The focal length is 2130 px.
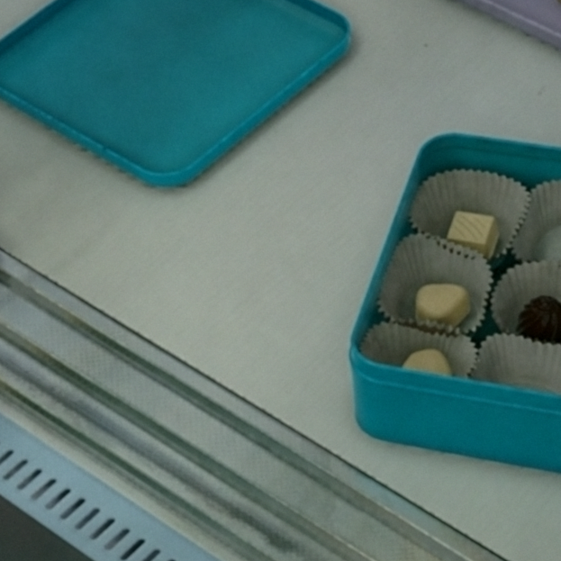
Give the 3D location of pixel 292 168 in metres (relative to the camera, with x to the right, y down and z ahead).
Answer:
(0.007, -0.067, 1.288)

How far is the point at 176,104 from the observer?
133.5cm

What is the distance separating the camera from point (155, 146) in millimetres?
1310

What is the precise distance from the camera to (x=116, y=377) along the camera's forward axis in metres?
1.181

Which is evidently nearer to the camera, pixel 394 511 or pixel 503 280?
pixel 394 511

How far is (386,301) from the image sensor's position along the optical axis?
117.5cm

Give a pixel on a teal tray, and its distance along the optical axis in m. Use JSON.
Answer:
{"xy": [179, 69], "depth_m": 1.359}

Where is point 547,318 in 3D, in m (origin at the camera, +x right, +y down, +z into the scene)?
(0.145, 0.021, 1.156)

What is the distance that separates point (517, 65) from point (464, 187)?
0.455ft

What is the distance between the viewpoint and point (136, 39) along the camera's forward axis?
1383 mm

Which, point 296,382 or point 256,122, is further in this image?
point 256,122

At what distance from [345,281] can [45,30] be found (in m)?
0.307

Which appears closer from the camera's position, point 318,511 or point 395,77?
point 318,511

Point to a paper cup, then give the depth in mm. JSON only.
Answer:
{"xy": [496, 192], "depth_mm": 1224}

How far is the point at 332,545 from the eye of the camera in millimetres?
1101

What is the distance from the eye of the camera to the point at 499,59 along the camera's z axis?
1341 mm

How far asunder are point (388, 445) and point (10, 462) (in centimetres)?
20.4

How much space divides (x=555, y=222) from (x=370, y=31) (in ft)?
0.703

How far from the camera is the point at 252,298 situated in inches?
47.87
